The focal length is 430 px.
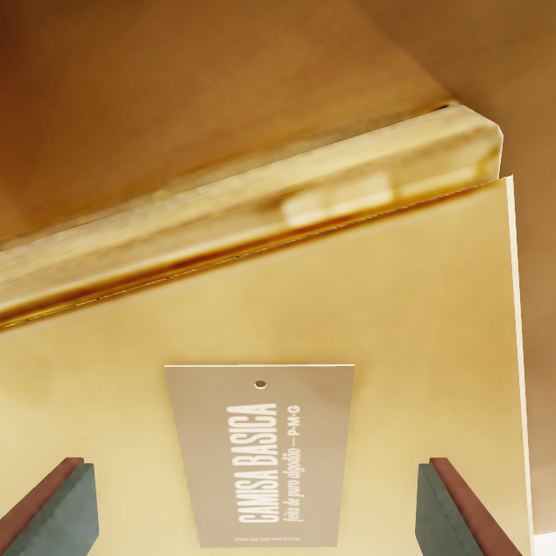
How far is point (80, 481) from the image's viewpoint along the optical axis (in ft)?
0.31

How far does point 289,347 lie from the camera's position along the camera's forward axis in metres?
0.11

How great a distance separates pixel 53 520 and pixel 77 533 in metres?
0.01

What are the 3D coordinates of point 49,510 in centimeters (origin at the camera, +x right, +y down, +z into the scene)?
(-4.5, 4.6, 8.5)

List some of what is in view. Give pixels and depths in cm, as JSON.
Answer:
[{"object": "brown tag", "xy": [260, 494], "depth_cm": 13.9}]

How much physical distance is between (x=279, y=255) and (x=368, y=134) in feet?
0.21

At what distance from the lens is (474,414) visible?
0.398ft

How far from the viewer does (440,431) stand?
125 mm

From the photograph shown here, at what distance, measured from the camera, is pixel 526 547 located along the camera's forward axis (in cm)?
15.6

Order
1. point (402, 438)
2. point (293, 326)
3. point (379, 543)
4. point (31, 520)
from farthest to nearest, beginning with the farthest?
point (379, 543) > point (402, 438) > point (293, 326) > point (31, 520)

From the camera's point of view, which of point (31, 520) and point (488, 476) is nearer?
point (31, 520)

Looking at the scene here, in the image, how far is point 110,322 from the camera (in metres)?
0.11

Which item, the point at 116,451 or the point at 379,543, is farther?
the point at 379,543

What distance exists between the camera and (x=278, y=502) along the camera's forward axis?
141 millimetres

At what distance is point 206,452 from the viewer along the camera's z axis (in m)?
0.13

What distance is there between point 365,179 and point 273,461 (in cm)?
9.0

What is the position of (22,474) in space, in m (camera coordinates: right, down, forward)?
(-0.082, 0.063, 0.138)

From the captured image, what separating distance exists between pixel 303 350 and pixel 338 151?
0.06 m
